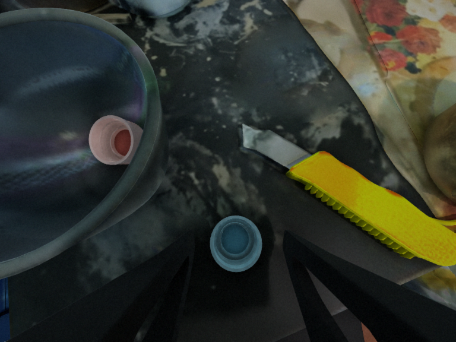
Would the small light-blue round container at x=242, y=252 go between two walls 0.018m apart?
No
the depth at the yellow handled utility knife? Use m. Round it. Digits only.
0.10
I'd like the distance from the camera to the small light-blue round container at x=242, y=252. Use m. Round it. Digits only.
0.11
